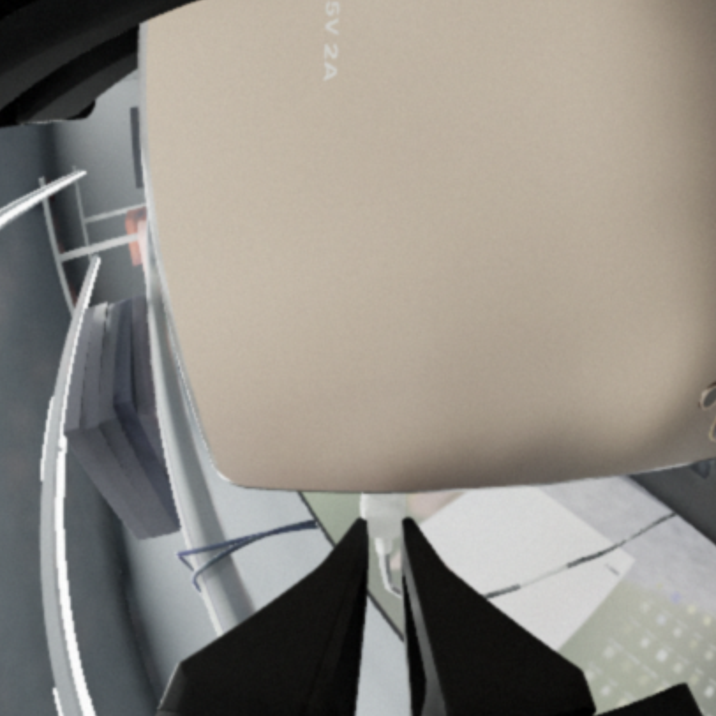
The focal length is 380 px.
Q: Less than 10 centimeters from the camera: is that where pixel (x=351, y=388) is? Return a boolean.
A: True
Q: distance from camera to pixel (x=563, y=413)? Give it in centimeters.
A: 7.8 centimeters
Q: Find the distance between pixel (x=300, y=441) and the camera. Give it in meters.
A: 0.083 meters
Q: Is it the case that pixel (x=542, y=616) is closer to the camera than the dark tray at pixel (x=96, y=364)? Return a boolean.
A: True
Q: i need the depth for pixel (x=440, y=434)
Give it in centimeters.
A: 8.1 centimeters
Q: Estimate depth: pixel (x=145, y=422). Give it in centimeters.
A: 49.0 centimeters
